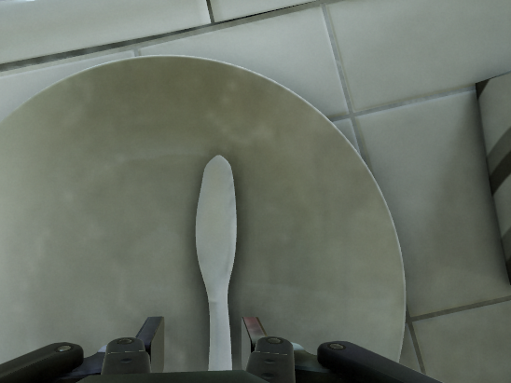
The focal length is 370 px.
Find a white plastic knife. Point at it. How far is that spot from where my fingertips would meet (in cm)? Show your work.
Where the fingertips would meet: at (204, 338), depth ~ 16.4 cm
White plastic knife: at (216, 280), depth ~ 17.8 cm
Ahead = object depth - fingertip depth = 17.8 - 16.4 = 1.4 cm
Right of the fingertips ~ 0.6 cm
Down from the fingertips ~ -2.1 cm
Total distance = sqrt(ahead**2 + right**2 + down**2) = sqrt(1.4**2 + 0.6**2 + (-2.1)**2) = 2.6 cm
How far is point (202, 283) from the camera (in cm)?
18.9
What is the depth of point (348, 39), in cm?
20.8
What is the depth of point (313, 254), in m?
0.18
